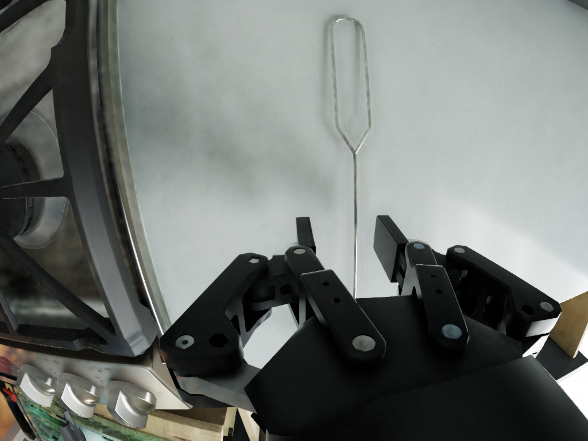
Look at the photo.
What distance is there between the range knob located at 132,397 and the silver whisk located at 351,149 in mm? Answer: 263 mm
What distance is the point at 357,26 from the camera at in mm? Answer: 159 mm
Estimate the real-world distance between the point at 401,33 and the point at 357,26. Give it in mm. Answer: 29 mm
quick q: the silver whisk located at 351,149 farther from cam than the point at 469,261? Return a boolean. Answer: true
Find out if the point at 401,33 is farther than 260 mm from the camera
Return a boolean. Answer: false
